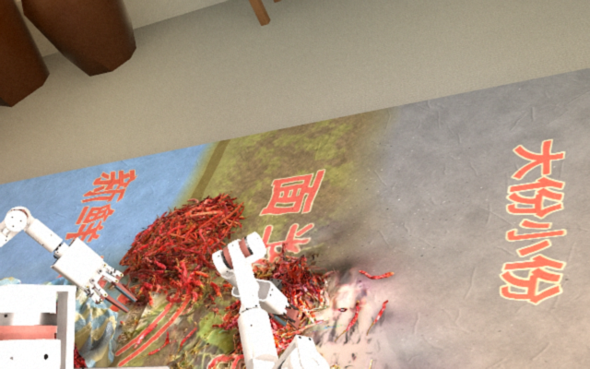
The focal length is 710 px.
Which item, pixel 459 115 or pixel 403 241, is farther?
pixel 459 115

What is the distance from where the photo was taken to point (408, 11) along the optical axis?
9.113 feet

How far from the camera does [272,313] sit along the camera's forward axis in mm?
1467

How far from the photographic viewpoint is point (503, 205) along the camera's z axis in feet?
5.738

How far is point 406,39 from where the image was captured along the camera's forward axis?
261.6 cm

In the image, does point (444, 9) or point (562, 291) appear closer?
point (562, 291)

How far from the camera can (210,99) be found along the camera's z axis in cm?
291.7

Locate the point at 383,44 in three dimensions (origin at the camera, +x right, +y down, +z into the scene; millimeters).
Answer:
(332, -521, 2655)

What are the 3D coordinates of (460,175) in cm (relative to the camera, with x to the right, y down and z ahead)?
(44.2, -2.3, 190.0)

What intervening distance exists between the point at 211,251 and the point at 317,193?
355 mm

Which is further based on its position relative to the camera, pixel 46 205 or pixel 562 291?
pixel 46 205

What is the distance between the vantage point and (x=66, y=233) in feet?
8.346

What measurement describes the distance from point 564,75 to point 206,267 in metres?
1.169

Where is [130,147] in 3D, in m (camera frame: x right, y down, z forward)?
(-0.667, -0.151, 2.886)

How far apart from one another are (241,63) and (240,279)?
194.6 cm

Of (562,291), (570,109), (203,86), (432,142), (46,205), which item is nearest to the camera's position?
(562,291)

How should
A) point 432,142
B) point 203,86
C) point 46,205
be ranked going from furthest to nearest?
1. point 203,86
2. point 46,205
3. point 432,142

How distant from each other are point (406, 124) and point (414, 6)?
79.7 centimetres

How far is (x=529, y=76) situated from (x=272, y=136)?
86.5 cm

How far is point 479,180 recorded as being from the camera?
185.4cm

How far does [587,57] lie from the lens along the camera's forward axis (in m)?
2.076

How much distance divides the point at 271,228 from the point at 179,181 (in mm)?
565

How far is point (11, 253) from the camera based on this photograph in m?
2.605
